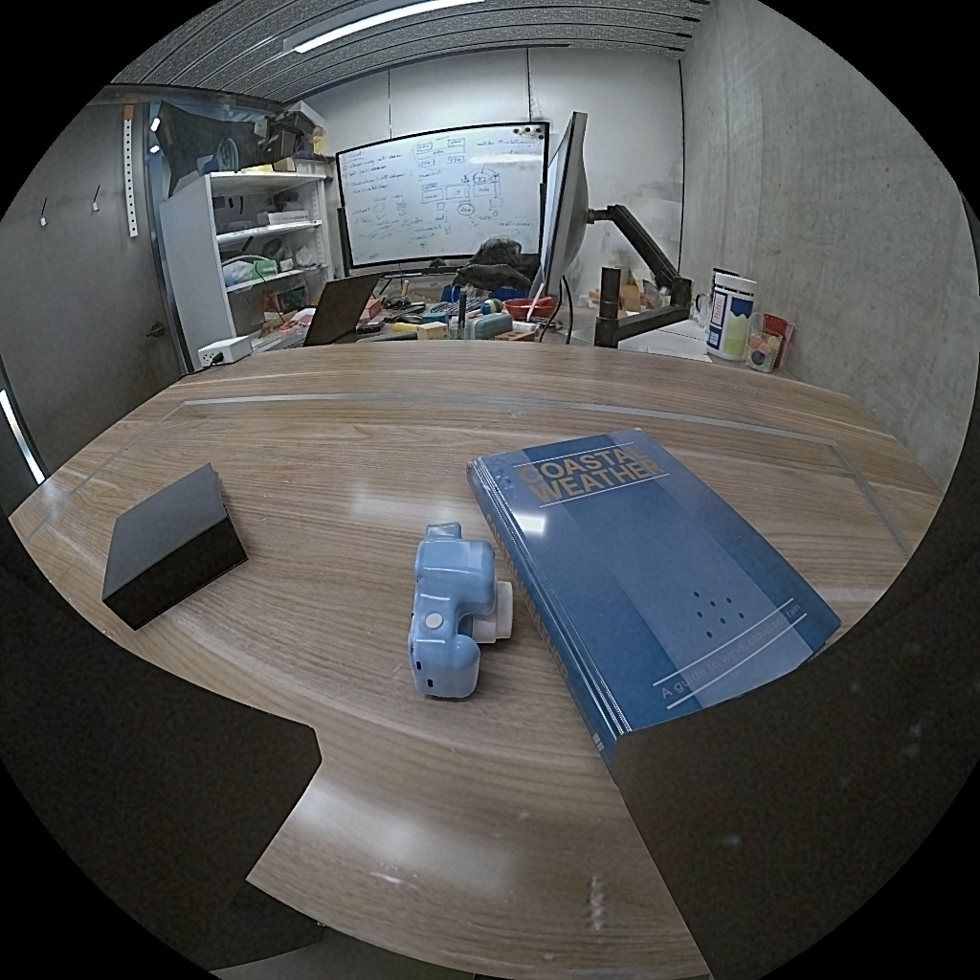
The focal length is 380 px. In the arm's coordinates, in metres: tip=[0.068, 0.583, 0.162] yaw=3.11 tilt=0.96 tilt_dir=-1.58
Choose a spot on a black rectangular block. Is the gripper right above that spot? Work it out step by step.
Black rectangular block: pixel (177, 564)
Spot straight below the gripper: (482, 799)
Offset right in the image: about -0.216 m
Offset up in the image: about 0.109 m
Image right, in the arm's axes = (cos(yaw), sin(yaw)) = (cos(3.11), sin(3.11)) = (-1.000, 0.032)
Image up, in the arm's axes = (-sin(yaw), cos(yaw)) = (-0.032, -1.000)
Move = offset right * image right + offset up * image up = -0.216 * (-1.000, 0.032) + 0.109 * (-0.032, -1.000) = (0.213, -0.116) m
New position = tip + move = (0.068, 0.583) + (0.213, -0.116) = (0.281, 0.467) m
Length of the move = sqrt(0.213^2 + (-0.116)^2) = 0.243 m
Lined up (within 0.02 m)? 0.243 >= 0.02, so no
